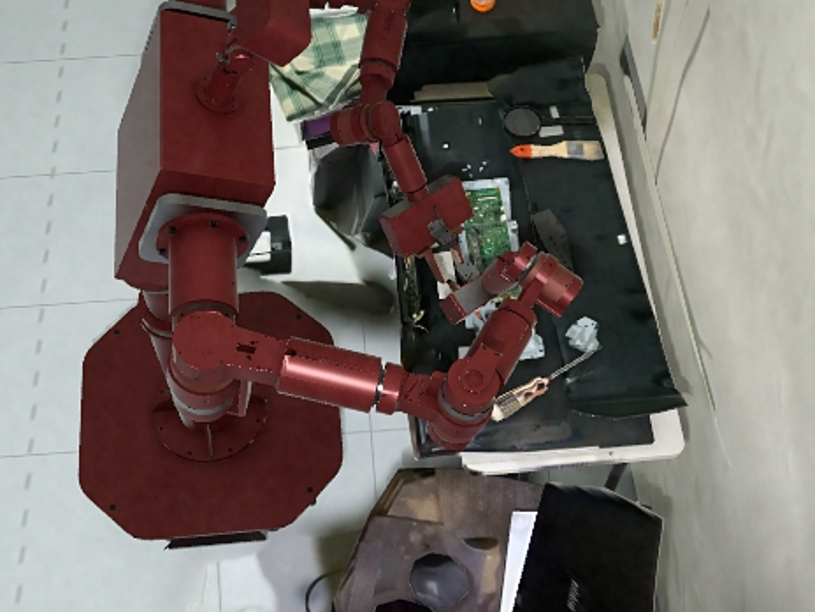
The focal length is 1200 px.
Query: If you measured straight from the black tv back cover seen at (638, 378) to the silvery metal plate seen at (496, 183) with a ruler, what would you get? (in meters) Leave out the unit.
Result: 0.45
Query: The dark grey computer mouse seen at (425, 577): how wide? (in meters) Leave out the unit.
Result: 0.10
Query: How far away does the silvery metal plate seen at (496, 183) sit from the point where this was shot? (in meters) Leave out the unit.
Result: 2.22
